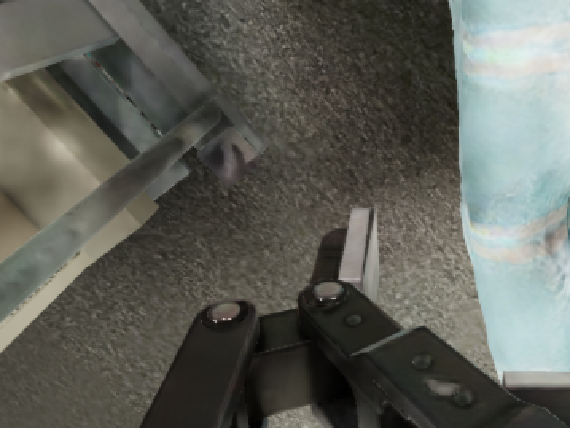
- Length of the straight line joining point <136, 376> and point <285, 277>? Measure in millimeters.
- 382 mm.
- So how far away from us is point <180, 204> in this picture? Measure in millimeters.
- 1075 mm.
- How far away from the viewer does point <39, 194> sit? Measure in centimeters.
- 79.5 cm.
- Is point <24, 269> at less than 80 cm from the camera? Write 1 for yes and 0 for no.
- 1
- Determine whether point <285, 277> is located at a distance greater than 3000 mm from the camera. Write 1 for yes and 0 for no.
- 0
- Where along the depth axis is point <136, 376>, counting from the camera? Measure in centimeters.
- 126.3 cm.
